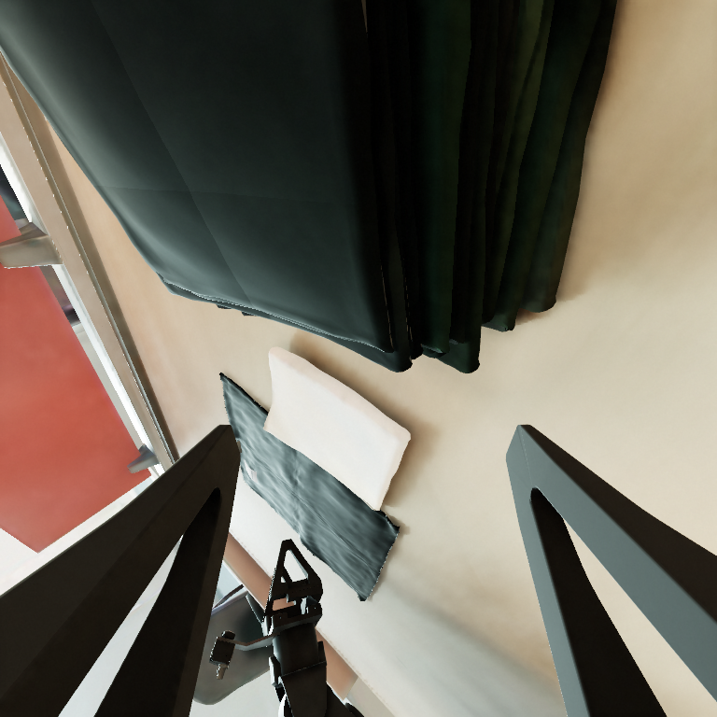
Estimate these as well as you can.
camera range to the folded black towel at (562, 93): 5.1 in
the folded white towel at (377, 453)/the point at (190, 424) closer to camera: The folded white towel at (377, 453)
the point at (536, 600)/the point at (219, 268) farther from lens: The point at (536, 600)
measured depth of the point at (596, 675): 2.8 in
camera range to the point at (370, 536): 17.9 in
depth reading for the point at (79, 513): 38.9 in
